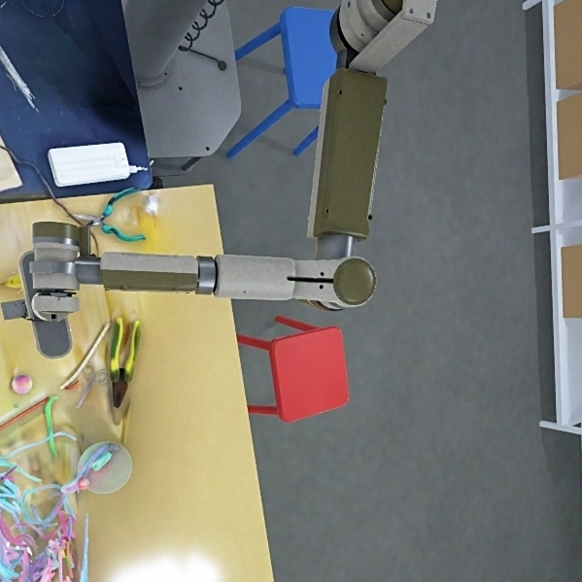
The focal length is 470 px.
Q: Is the stool @ (x=299, y=57) further away from the camera than point (x=10, y=496)? Answer in JSON.
A: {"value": true}
Q: Point (x=183, y=34) and the translucent disc @ (x=115, y=470): distance? Use inches. Answer in JSON.
A: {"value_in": 41.5}
Q: Let me check the distance from the stool @ (x=299, y=57) to point (x=55, y=511). Use inches. Answer in JSON.
A: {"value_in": 58.2}
Q: Tell me the distance from the viewpoint to point (x=165, y=97). Use inches. Answer in JSON.
A: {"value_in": 57.6}
Q: Which is at less depth: the translucent disc @ (x=115, y=470) or point (x=325, y=224)? Answer in JSON.
A: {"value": "point (x=325, y=224)"}
Q: How far is point (x=183, y=34) from where the picture was taken? Use inches. Answer in JSON.
A: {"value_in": 49.2}
Q: Estimate the distance from the camera to point (x=55, y=511). Use inches. Answer in JSON.
A: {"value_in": 34.6}
Q: Let me know the depth of point (x=100, y=273). Use inches. Answer in JSON.
A: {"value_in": 20.5}
